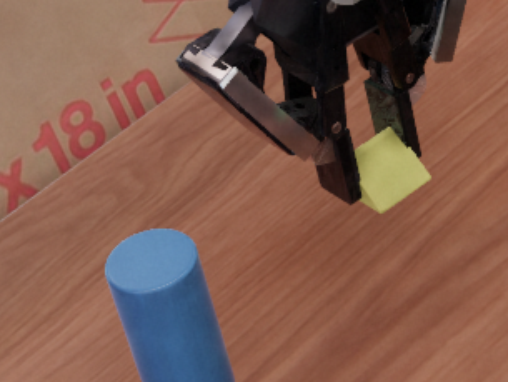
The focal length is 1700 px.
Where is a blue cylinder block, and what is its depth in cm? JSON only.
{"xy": [187, 336], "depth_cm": 53.8}
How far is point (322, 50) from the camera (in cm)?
65.7
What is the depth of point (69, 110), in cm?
90.5
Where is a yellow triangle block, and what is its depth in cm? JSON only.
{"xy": [387, 167], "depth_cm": 71.4}
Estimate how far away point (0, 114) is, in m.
0.88
